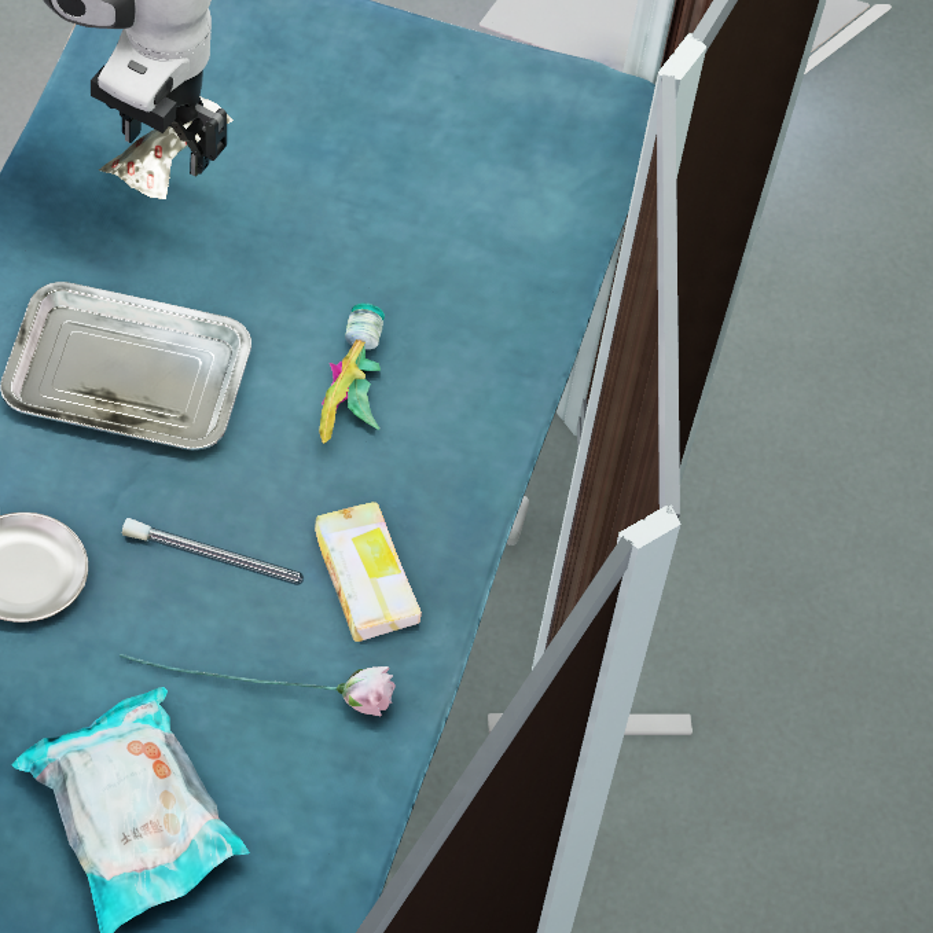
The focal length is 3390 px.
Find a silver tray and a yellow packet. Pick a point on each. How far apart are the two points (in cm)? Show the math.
Silver tray: at (69, 345), depth: about 369.2 cm
Yellow packet: at (375, 580), depth: about 352.7 cm
Offset in the image plane: about 42.0 cm
Depth offset = 369.2 - 352.7 = 16.5 cm
Total distance = sqrt(offset in the image plane^2 + depth offset^2) = sqrt(42.0^2 + 16.5^2) = 45.1 cm
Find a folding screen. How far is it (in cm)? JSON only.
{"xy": [520, 826], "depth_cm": 252.1}
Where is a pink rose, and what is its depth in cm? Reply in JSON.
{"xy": [364, 690], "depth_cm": 342.8}
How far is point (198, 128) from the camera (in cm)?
362.1
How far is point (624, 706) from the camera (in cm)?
257.2
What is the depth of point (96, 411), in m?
3.646
